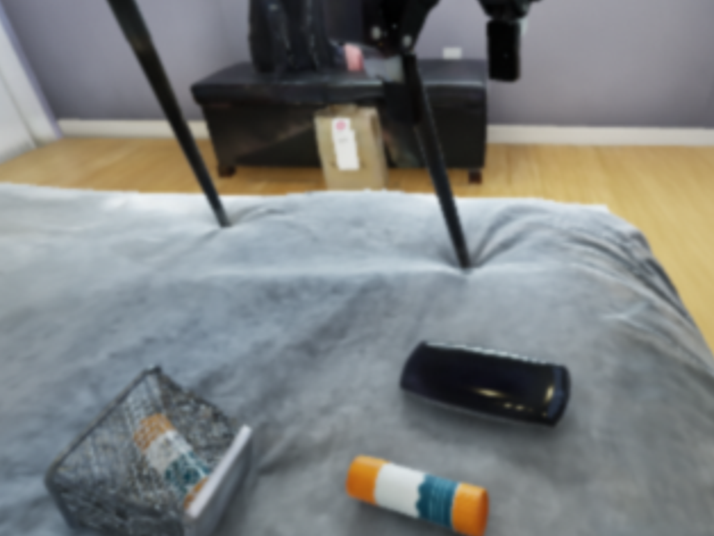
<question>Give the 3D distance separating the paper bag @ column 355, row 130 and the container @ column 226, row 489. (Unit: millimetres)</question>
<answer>I get 1306 millimeters.</answer>
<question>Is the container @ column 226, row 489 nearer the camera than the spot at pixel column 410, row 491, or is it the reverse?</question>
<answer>The closer one is the spot at pixel column 410, row 491.</answer>
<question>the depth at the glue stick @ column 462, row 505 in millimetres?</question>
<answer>Approximately 317 millimeters.</answer>
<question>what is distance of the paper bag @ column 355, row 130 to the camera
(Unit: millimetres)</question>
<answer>1511 millimeters or so.</answer>
